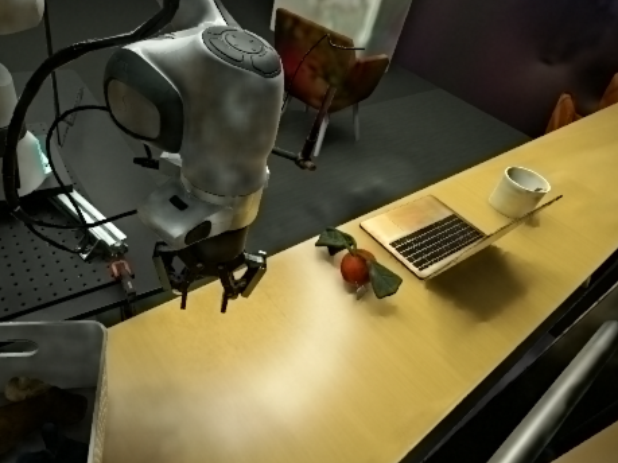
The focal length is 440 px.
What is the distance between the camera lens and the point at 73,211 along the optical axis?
83.4cm

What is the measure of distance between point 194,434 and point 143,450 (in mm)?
76

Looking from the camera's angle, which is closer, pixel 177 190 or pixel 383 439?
pixel 177 190

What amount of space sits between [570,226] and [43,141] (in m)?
1.432

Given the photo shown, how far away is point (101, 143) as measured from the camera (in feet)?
3.668

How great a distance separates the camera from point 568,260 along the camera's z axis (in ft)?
3.994

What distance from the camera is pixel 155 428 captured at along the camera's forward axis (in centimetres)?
63.0

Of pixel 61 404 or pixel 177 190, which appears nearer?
pixel 177 190

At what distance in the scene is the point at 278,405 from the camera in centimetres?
70.7

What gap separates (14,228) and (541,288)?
3.889 ft

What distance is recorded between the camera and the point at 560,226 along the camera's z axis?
1338 millimetres

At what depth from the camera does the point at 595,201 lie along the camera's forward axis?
150.8cm

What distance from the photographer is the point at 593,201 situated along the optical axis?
1.504 meters

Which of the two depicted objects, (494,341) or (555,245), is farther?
(555,245)

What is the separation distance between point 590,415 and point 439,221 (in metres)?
0.533

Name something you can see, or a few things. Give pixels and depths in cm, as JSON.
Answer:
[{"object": "red plush toy", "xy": [388, 284], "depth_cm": 89.4}, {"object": "white cup", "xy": [506, 195], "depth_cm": 128.4}, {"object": "laptop", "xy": [401, 229], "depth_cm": 113.1}]

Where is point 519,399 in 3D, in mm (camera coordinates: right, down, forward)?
(446, 360, 965)

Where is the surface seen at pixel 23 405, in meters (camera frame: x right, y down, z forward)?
(-0.385, 0.235, 0.549)
